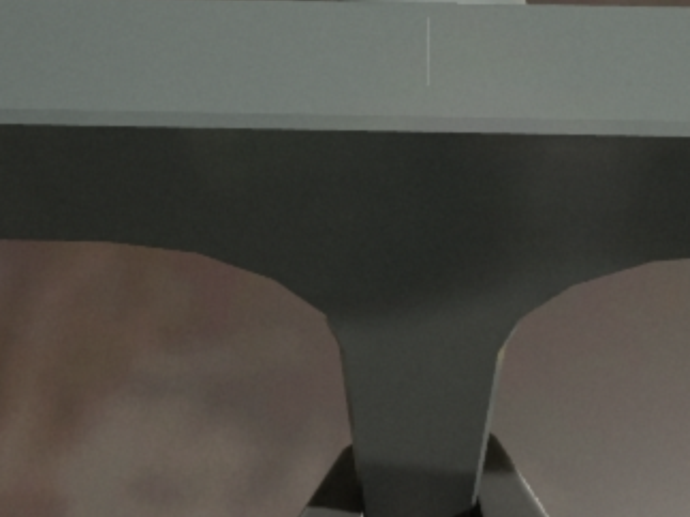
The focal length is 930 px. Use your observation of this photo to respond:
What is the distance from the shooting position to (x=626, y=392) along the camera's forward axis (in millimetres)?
238

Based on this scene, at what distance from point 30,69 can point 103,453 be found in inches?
8.14

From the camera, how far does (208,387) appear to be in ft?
0.81

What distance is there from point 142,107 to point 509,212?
0.063 feet

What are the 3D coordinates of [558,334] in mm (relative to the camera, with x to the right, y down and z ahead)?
(58, 21, 249)

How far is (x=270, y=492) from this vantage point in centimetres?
23.0

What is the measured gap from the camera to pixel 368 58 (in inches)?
1.81

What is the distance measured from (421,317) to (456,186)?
0.01 meters

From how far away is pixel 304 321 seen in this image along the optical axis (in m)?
0.26

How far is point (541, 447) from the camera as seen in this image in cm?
23.1

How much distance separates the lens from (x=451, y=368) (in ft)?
0.21

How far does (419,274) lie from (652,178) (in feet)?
0.05

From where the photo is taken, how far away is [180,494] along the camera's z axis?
23.2 centimetres

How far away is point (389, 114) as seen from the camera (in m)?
0.04

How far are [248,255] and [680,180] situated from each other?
24 millimetres

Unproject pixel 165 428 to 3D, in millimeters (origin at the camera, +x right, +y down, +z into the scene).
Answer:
(-46, 44, 242)

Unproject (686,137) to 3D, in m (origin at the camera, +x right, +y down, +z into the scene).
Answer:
(0.016, -0.006, 0.043)
